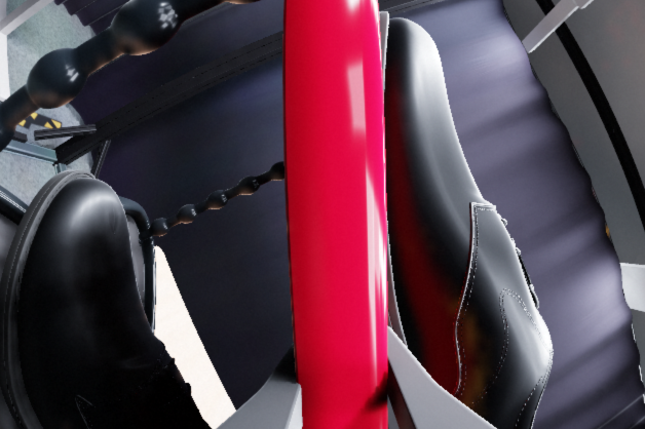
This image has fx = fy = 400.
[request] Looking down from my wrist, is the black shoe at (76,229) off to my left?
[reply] Yes
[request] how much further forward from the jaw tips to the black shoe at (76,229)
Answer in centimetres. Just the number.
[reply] 7.6
